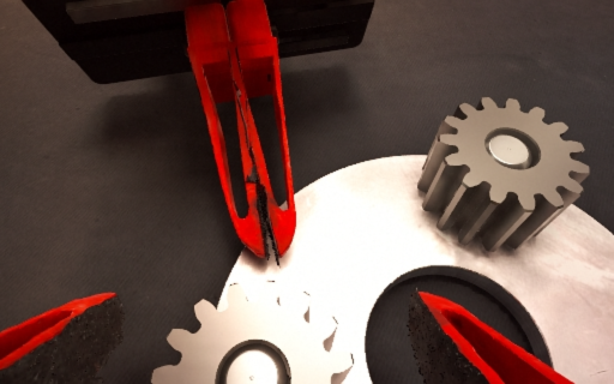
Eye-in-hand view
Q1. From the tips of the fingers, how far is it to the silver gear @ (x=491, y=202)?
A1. It's 6.7 cm.

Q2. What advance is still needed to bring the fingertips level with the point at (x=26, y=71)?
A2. Roughly 11.0 cm ahead of the tips.

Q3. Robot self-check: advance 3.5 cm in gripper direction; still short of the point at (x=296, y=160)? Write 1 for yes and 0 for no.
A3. 1

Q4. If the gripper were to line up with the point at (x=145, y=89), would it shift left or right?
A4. My answer: left.

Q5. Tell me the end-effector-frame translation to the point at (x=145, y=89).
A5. Using the gripper's own axes, the move from the fingertips to the point at (x=145, y=89) is 6.3 cm left, 5.8 cm up and 10.2 cm forward.

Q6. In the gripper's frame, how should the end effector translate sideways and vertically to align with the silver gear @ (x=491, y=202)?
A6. The gripper should go 5.8 cm right and 2.5 cm up.

